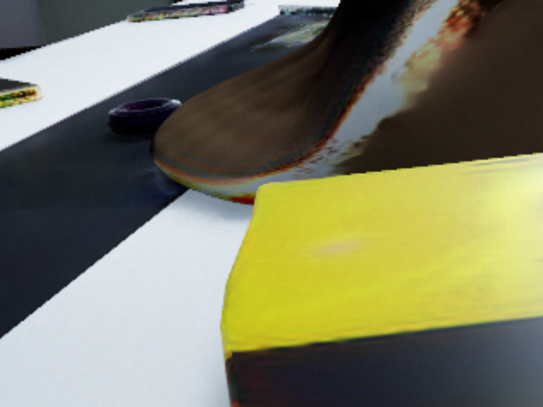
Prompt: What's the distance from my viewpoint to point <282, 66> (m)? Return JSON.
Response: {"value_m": 0.533}

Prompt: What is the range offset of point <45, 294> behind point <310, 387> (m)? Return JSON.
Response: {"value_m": 0.185}

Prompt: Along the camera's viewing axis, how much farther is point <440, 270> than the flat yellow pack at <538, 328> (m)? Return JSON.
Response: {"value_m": 0.039}

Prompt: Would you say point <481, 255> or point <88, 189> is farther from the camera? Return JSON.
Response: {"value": "point <88, 189>"}

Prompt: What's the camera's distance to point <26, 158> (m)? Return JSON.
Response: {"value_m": 0.613}

